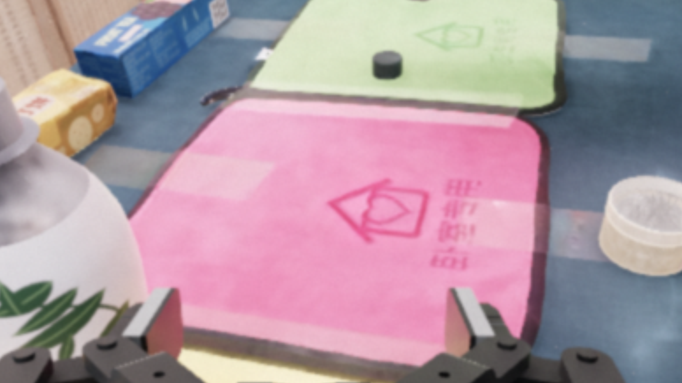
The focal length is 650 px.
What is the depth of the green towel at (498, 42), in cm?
68.5
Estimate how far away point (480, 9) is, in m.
0.74
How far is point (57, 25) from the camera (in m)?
1.10
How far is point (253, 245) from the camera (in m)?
0.46
